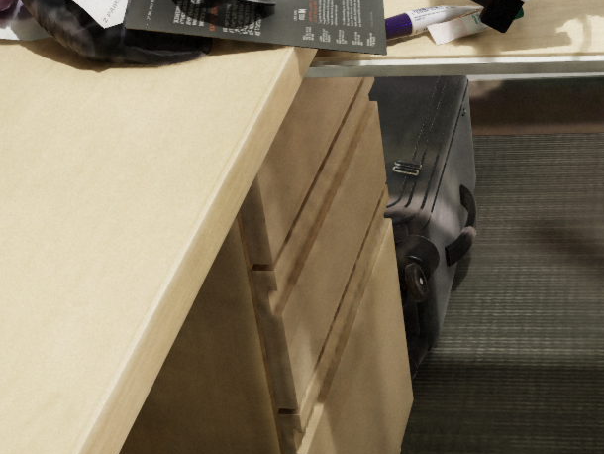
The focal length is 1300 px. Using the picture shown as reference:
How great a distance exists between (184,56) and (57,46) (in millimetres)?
101

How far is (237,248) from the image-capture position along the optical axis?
102.0 centimetres

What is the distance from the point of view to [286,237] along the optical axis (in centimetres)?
106.3

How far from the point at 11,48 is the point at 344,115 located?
448mm

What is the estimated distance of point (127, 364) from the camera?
530 mm

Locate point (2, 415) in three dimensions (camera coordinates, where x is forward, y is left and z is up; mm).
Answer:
(511, 115, -73)

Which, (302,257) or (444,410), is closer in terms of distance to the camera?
(302,257)

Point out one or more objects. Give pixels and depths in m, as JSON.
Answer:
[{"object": "white tube", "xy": [469, 21], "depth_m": 0.937}]

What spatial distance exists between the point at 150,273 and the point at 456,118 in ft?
4.478

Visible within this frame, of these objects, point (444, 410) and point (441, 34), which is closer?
point (441, 34)

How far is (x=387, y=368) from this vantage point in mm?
1420

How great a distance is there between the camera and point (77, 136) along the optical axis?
0.715 m

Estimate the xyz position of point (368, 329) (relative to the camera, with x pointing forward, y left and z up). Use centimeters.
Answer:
(133.3, -6.8, -10.4)

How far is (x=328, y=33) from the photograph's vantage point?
79.5 cm

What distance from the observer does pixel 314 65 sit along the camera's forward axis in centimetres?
94.0

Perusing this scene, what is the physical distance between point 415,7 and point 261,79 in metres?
0.291

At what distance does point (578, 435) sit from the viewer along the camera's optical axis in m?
1.580

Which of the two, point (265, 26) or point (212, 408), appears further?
point (212, 408)
